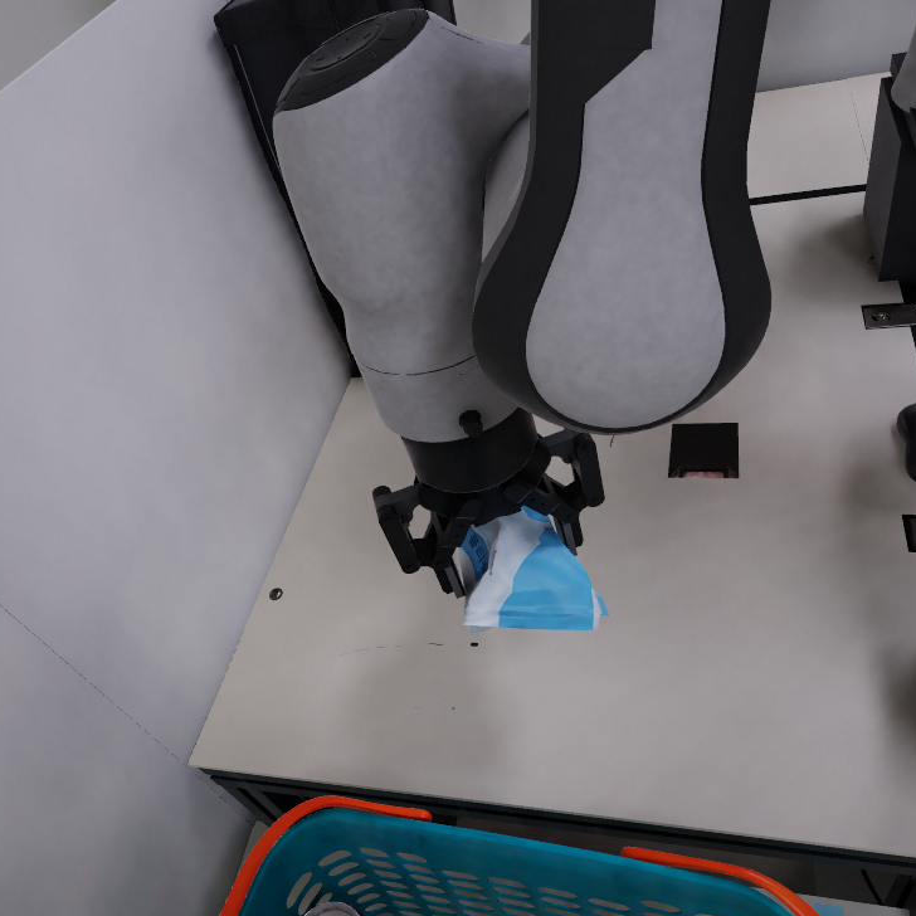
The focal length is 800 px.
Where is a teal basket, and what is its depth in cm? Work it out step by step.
Location: (623, 878)
Endpoints: (235, 880), (776, 880)
Size in pixels = 776 − 235 = 541 px
Actual size ≈ 34.1 cm
Depth = focal length × actual size ÷ size in pixels = 800 × 34.1 ÷ 541 = 50.4 cm
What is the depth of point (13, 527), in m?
0.499
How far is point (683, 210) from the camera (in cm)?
23.0
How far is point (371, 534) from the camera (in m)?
0.778
